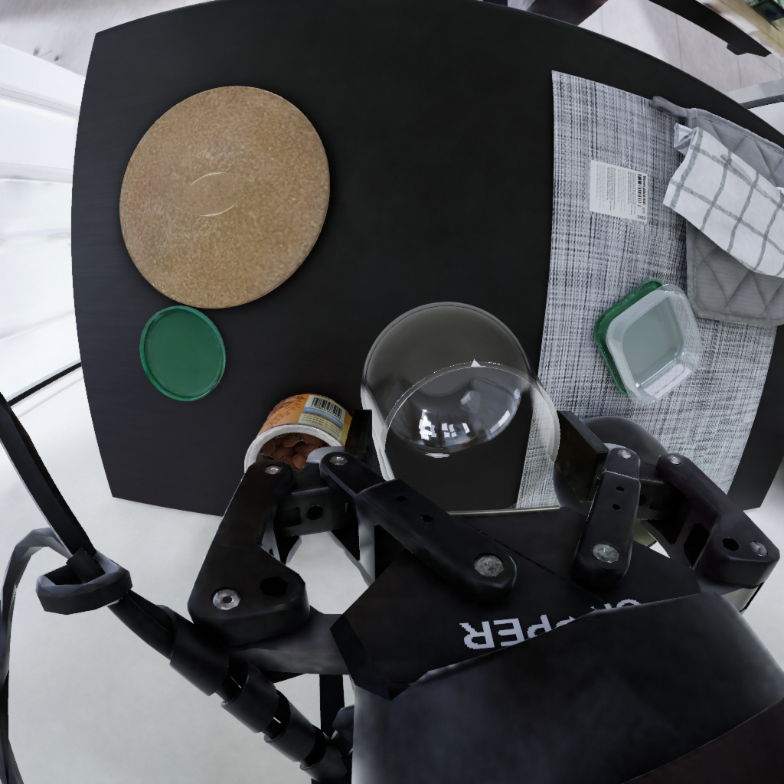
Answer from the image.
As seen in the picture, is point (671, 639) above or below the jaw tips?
below
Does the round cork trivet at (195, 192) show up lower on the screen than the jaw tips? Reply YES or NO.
NO
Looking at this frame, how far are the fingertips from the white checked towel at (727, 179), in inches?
13in
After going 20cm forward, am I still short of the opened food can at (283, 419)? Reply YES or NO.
NO
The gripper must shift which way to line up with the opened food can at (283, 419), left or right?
left
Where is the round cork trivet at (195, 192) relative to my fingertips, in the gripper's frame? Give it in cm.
left by 18cm, up by 13cm, forward by 15cm
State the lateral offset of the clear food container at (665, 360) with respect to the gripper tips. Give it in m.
right by 0.23m
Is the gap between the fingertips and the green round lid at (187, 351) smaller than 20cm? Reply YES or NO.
NO
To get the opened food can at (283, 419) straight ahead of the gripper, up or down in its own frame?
down
